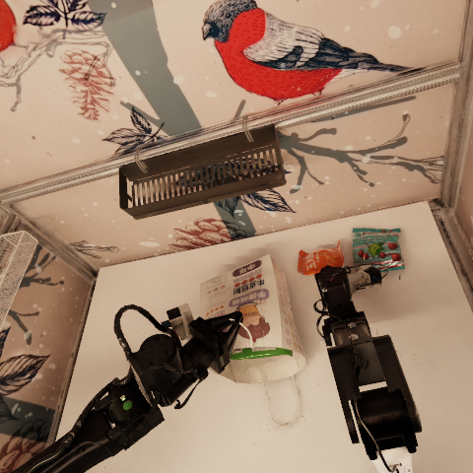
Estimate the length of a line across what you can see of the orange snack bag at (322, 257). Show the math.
True size ~ 12.2 cm
Edges: (297, 264), (341, 253)
Size in pixels = sqrt((341 - 297)**2 + (264 - 253)**2) = 45 px
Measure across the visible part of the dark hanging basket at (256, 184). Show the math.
True size ~ 40.7 cm
Edges: (119, 184), (279, 146)
Size in pixels = sqrt((279 - 119)**2 + (184 - 146)**2) = 164 px
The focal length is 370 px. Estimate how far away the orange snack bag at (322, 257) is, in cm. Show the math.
Distance from the camera = focal length * true size / size in pixels = 370 * 12.2 / 45 = 100.3 cm
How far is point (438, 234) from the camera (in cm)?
99.6
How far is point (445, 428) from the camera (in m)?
0.754
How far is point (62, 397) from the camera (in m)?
1.138
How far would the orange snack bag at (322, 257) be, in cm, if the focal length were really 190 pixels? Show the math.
Distance from the camera = focal length * true size / size in pixels = 190 * 12.2 / 45 = 51.5 cm
